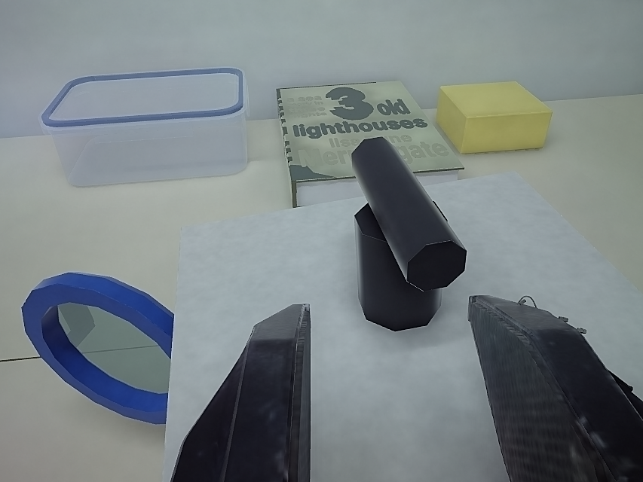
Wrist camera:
range to the clear plastic box at (225, 139)	525 mm
depth separation the surface at (626, 135) to the surface at (410, 76)	93 mm
direct distance the clear plastic box at (225, 139)–the yellow box at (515, 119)	314 mm
depth at the surface at (423, 239)	106 mm
measured depth of the yellow box at (515, 119)	563 mm
